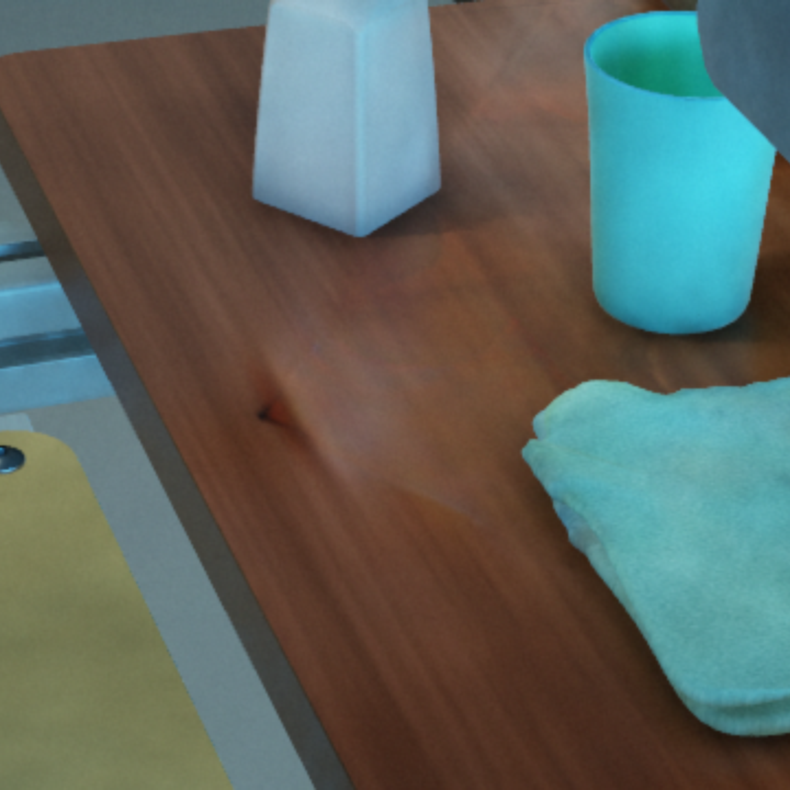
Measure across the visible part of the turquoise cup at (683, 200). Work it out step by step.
Physical size ~ 7.8 cm
Edge pixels: (676, 11), (688, 333)
Apparent size = sqrt((688 - 676)**2 + (333 - 11)**2) = 322 px
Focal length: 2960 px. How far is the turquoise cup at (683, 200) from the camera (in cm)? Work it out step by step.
Depth = focal length * physical size / apparent size = 2960 * 7.8 / 322 = 71.7 cm
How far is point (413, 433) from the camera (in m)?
0.671
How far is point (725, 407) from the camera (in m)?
0.668
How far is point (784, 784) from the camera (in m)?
0.572
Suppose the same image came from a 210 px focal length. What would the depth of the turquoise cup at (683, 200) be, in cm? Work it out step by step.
Depth = focal length * physical size / apparent size = 210 * 7.8 / 322 = 5.1 cm
